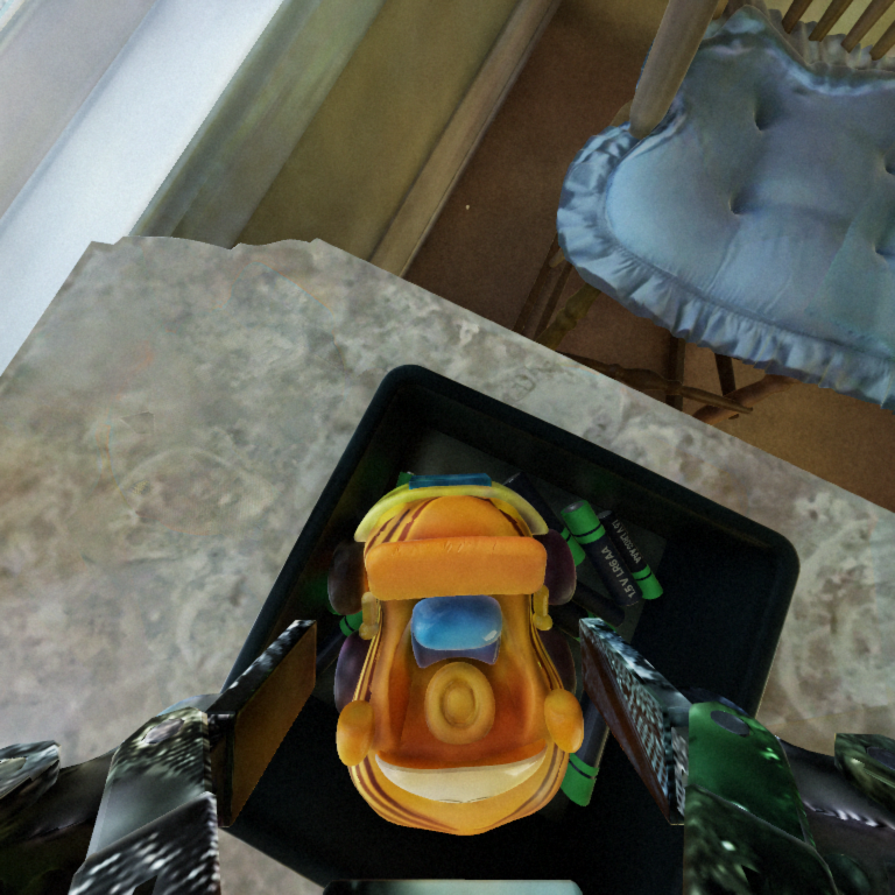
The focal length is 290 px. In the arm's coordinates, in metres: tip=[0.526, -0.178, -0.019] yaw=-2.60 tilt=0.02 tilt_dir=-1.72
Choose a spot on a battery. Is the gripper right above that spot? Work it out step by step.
Battery: at (606, 607)
Where the gripper would land: (448, 618)
Error right in the image ≈ 0.075 m
Error up in the image ≈ -0.005 m (measured in the arm's xy plane; from this camera angle, the point appears above the landing spot)
Image right, in the arm's axes = (cos(yaw), sin(yaw)) = (cos(-2.60), sin(-2.60)) = (-0.857, -0.516)
Image up, in the arm's axes = (-sin(yaw), cos(yaw)) = (0.516, -0.857)
Move = error right · image right + error up · image up = 0.075 · (-0.857, -0.516) + (-0.005) · (0.516, -0.857) = (-0.067, -0.034) m
New position = tip + move = (0.526, -0.178) + (-0.067, -0.034) = (0.459, -0.212) m
Length of the move = √((-0.067)² + (-0.034)²) = 0.075 m
Lined up (within 0.02 m)? 0.075 ≥ 0.02, so no
